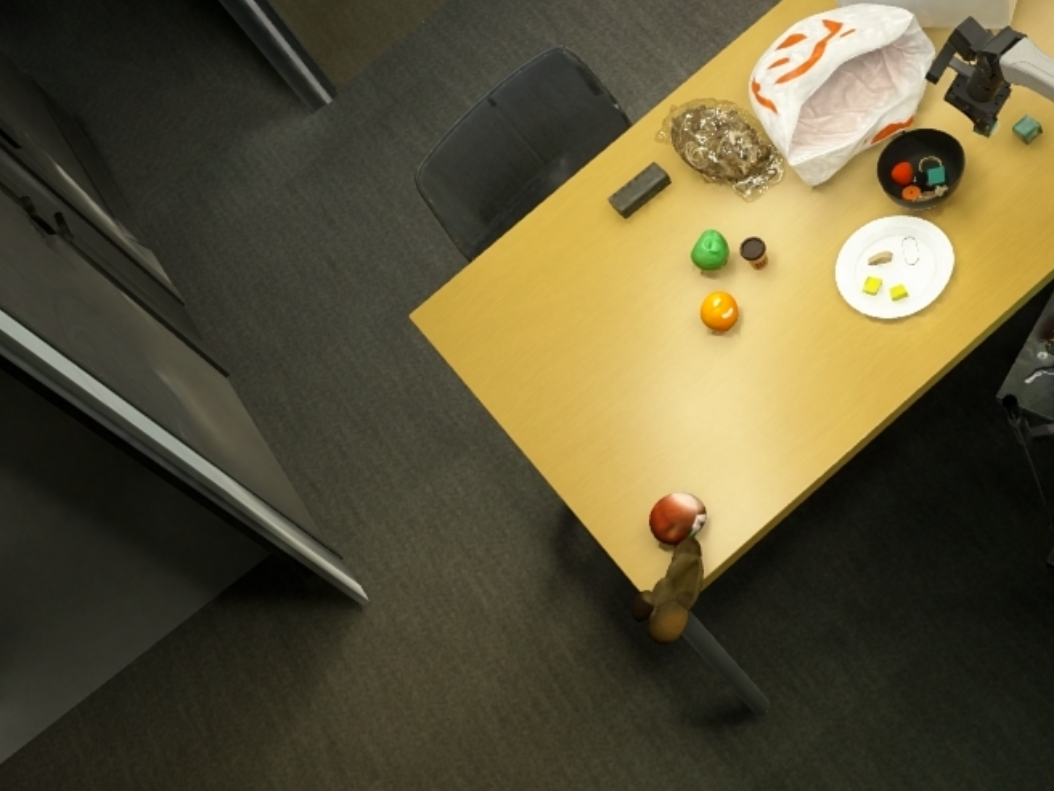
Is the breadth of the white bag at (852, 55) smaller than 0.2 meters? Return JSON.
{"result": false}
How far is the white bag at (852, 55) from me, looking through this camera in metres? Return JSON.
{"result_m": 2.96}
Check whether the width of the white plate at (931, 246) is under 0.5 meters. Return JSON.
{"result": true}
I need the actual distance from the white bag at (852, 55) to the brown toy at (677, 581), not the on-screen one. [metres] Return JSON.
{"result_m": 1.11}
